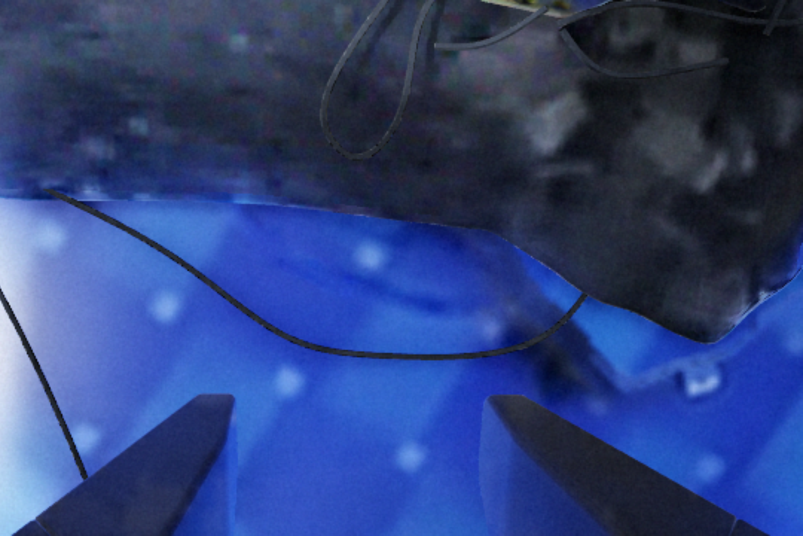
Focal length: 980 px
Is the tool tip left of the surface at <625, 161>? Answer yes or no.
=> Yes
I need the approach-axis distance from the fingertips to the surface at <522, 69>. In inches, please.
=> Roughly 1.7 inches
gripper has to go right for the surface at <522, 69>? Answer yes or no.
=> Yes
